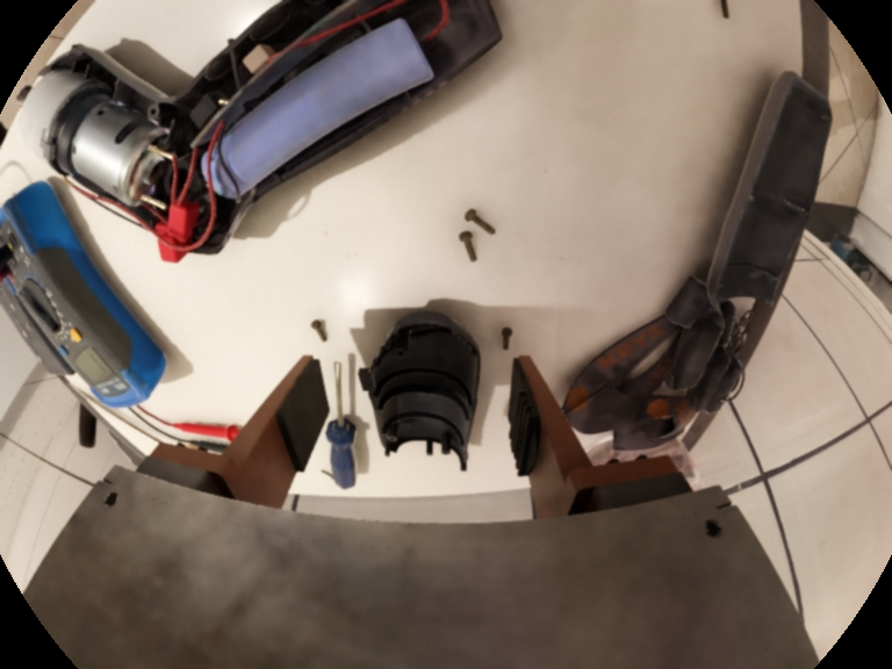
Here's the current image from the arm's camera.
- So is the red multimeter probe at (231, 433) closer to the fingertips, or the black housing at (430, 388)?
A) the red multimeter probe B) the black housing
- B) the black housing
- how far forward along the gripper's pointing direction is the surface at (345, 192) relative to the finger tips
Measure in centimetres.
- 0.7 centimetres
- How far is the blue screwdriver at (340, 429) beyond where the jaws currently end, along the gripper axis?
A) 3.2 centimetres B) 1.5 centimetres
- A) 3.2 centimetres
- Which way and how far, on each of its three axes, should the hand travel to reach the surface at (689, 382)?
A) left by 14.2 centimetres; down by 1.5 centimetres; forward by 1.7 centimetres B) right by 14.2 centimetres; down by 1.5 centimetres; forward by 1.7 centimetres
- B) right by 14.2 centimetres; down by 1.5 centimetres; forward by 1.7 centimetres
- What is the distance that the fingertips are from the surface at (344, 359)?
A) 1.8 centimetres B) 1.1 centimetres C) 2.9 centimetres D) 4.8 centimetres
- D) 4.8 centimetres
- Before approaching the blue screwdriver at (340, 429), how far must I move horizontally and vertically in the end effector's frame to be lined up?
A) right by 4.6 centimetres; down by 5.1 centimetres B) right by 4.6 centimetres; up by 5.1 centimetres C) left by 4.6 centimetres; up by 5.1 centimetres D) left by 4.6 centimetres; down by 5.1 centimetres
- D) left by 4.6 centimetres; down by 5.1 centimetres
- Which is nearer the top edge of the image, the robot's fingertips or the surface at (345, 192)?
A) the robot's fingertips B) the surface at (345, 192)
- B) the surface at (345, 192)
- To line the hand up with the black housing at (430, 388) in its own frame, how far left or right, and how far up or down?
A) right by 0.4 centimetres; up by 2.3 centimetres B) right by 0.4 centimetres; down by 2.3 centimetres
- B) right by 0.4 centimetres; down by 2.3 centimetres
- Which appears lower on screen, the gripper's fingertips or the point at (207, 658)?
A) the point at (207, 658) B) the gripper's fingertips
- A) the point at (207, 658)
